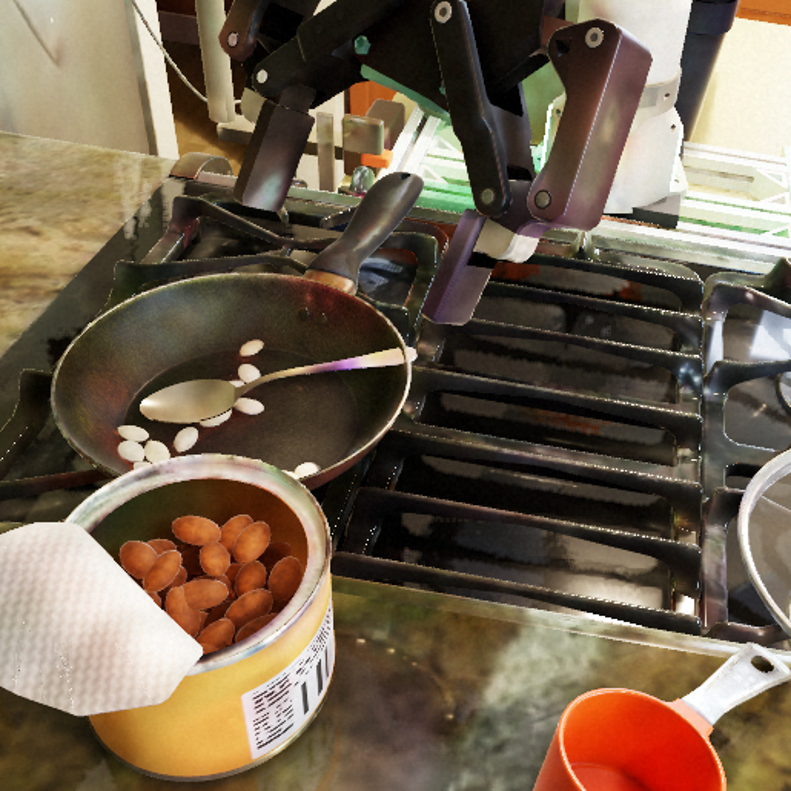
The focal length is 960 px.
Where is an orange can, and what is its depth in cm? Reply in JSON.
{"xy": [186, 711], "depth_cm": 27.6}
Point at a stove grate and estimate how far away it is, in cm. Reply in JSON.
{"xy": [782, 280], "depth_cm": 80.2}
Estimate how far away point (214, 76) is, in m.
1.167
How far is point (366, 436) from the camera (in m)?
0.572
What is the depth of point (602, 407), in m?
0.639
